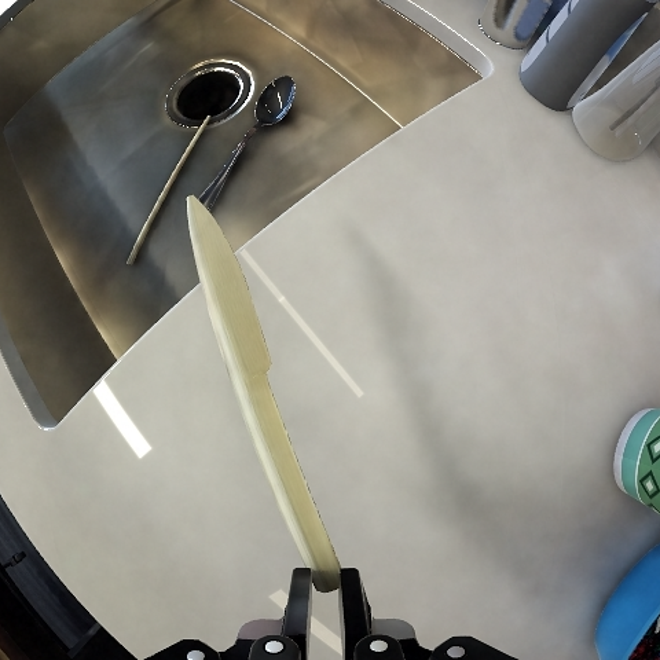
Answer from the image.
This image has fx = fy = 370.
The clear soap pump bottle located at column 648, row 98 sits 31 cm from the gripper's fingertips.
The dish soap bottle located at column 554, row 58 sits 30 cm from the gripper's fingertips.
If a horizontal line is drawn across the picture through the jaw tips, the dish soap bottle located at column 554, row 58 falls above it.
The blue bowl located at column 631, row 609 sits 24 cm from the gripper's fingertips.
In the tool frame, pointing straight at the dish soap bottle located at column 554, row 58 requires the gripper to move up.
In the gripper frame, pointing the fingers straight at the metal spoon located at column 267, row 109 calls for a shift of 7 cm left and 36 cm up.
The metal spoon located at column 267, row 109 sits 45 cm from the gripper's fingertips.
